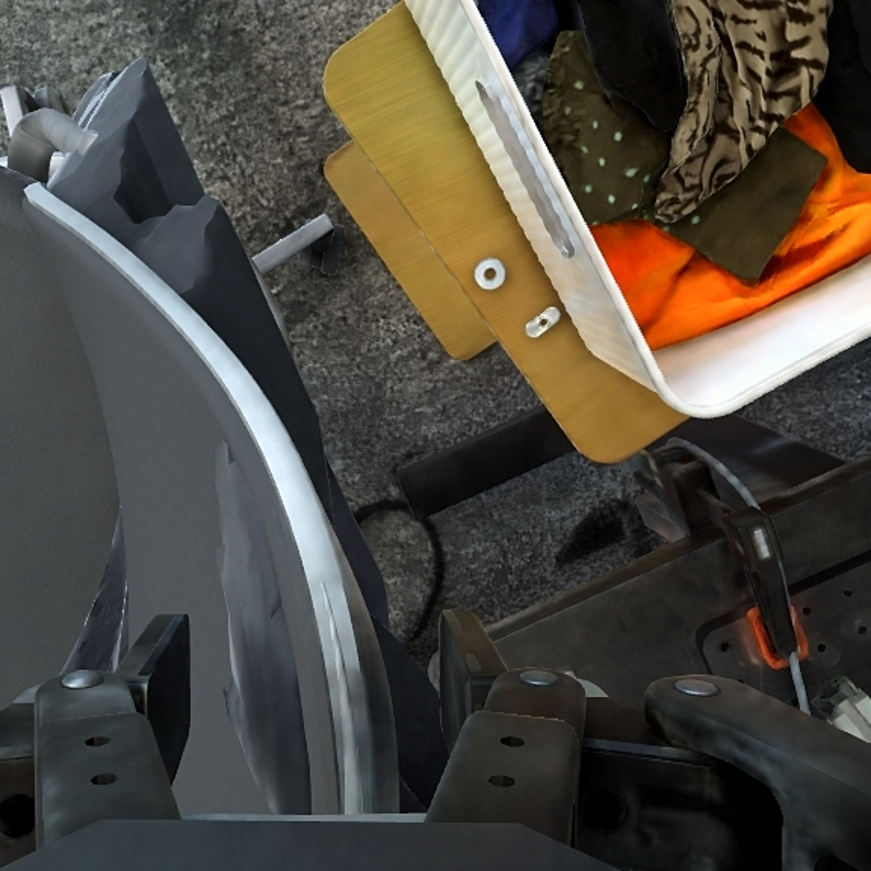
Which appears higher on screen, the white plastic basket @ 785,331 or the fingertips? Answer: the white plastic basket @ 785,331
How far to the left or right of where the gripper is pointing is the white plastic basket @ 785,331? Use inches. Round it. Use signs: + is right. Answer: +9
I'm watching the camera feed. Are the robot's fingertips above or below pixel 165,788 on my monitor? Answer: above
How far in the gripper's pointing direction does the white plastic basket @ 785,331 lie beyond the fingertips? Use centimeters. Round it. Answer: 33
